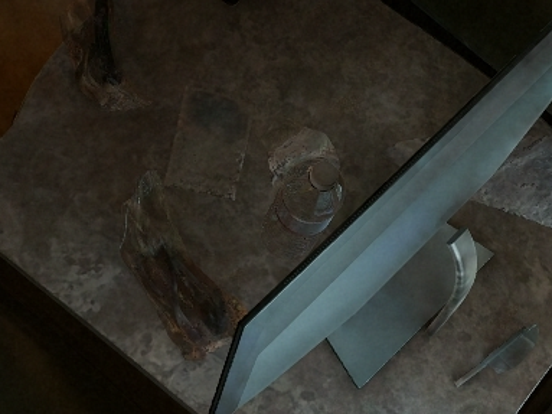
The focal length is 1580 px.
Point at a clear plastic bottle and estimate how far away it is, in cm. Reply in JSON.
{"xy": [296, 238], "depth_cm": 169.5}
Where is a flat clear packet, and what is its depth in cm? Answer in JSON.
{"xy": [199, 156], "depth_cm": 177.4}
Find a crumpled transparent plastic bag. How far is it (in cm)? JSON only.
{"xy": [144, 231], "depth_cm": 170.2}
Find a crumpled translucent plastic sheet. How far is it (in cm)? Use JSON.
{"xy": [531, 189], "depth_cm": 184.1}
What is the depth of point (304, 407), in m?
1.74
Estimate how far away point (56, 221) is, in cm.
173.1
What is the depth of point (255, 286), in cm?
176.0
